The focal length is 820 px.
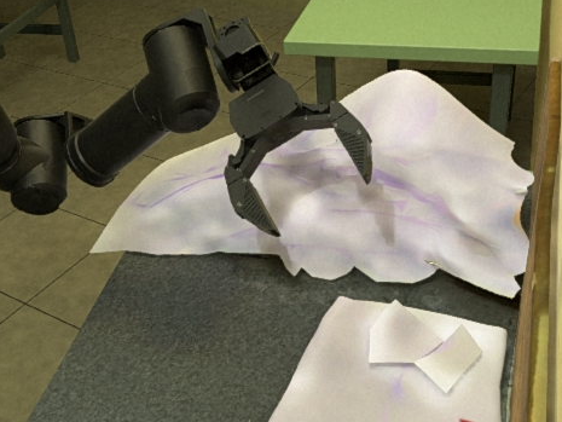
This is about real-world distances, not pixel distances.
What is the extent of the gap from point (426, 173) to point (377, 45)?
2.453ft

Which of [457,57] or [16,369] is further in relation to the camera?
[16,369]

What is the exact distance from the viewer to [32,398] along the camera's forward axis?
6.597 ft

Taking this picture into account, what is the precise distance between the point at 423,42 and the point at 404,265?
78.8cm

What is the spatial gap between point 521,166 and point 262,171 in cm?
175.4

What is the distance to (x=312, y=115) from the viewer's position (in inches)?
35.91

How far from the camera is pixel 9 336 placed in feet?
7.224

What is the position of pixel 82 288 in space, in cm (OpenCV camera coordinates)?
(-57.2, 22.4, 235.4)

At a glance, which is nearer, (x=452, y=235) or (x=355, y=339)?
(x=355, y=339)

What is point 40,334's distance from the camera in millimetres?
2202

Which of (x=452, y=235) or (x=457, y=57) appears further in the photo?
(x=457, y=57)

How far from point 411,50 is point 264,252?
0.792 meters

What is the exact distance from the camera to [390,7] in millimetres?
1951

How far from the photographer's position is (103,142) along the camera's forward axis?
1048 millimetres

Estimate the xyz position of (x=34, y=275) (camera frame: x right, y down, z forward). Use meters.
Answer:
(-0.734, 0.191, 2.420)

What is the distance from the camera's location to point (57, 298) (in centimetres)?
232.5

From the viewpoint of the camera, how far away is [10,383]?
80.94 inches
